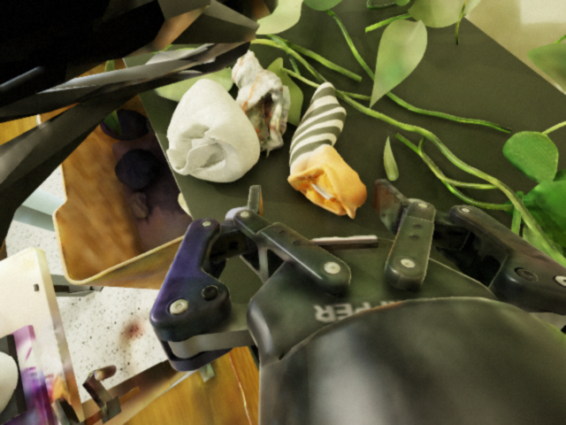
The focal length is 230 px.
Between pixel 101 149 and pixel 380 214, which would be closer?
pixel 380 214

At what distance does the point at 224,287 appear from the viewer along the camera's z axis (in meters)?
0.078

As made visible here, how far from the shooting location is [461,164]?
0.547ft

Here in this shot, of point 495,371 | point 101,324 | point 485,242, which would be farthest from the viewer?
point 101,324

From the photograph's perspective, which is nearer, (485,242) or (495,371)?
(495,371)

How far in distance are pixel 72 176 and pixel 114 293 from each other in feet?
5.355

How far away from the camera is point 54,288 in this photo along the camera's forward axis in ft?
2.080

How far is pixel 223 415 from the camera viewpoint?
1329 millimetres

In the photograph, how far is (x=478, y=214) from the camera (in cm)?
11.2

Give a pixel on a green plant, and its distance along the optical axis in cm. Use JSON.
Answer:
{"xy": [549, 203], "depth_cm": 16.1}

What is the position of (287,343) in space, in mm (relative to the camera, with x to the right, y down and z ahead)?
(1, 35, 63)

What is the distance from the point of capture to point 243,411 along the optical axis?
1.335 metres

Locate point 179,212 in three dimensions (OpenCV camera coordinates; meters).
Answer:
(-0.175, 0.001, 0.388)

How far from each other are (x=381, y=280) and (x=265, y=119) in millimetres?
176

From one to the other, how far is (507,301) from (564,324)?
18mm

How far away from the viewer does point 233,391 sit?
1.368 m

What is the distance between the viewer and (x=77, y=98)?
0.036 m

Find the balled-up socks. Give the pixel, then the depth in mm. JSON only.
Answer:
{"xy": [218, 148], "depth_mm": 176}
